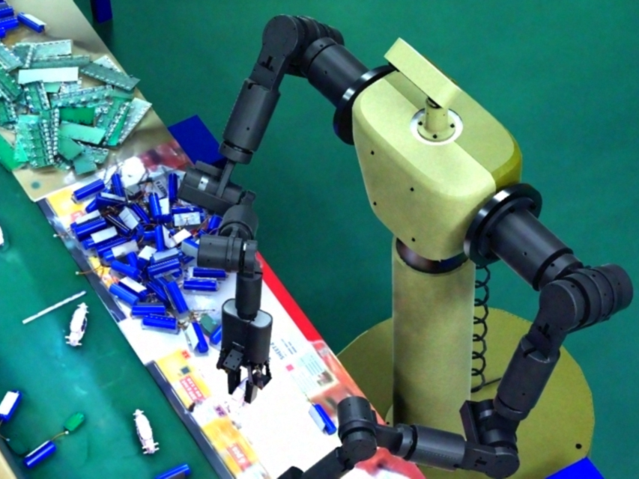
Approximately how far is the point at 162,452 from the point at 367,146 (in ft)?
2.303

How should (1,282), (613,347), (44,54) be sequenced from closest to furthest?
(1,282)
(44,54)
(613,347)

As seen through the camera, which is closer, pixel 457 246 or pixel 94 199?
pixel 457 246

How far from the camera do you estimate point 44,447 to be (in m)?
4.162

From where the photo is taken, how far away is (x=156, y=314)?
4.345 metres

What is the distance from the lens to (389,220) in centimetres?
406.3

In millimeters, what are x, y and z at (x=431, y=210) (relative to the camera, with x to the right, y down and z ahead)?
(193, -50, 3903)

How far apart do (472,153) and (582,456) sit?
0.962 meters

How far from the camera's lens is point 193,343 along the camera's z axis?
169.98 inches

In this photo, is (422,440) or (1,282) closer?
(422,440)

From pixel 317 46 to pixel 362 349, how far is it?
87.5 centimetres

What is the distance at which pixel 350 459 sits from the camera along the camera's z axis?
3815 mm

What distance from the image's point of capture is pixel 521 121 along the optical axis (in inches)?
223.11

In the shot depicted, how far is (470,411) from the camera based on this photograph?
13.061 ft

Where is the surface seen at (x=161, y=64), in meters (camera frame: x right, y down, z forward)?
(-0.408, -0.452, 5.828)

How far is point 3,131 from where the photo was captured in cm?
469.3

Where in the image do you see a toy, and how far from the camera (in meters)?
(241, 388), 4.200 meters

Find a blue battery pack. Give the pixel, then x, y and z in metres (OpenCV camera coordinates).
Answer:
(31, 460), at (-0.529, 0.407, 4.147)

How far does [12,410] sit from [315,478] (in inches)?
27.51
